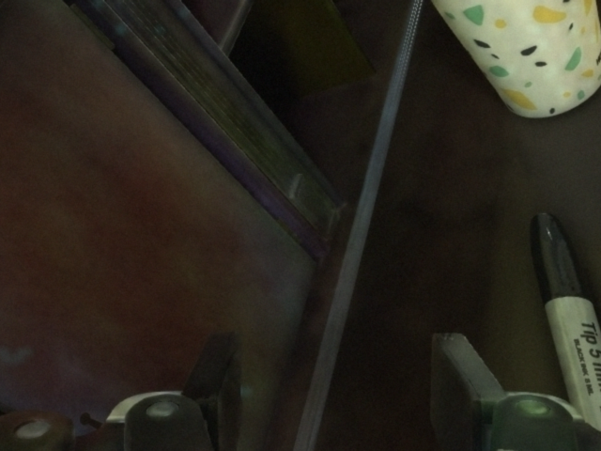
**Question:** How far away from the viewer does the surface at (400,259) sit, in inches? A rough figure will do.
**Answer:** 14in

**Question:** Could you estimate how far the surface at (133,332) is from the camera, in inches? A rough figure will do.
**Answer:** 11in

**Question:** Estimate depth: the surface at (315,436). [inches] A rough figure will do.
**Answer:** 13in

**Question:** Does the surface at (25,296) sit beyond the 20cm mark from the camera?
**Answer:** yep

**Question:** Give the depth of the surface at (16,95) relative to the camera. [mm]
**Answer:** 245mm

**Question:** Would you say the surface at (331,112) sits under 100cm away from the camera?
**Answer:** yep

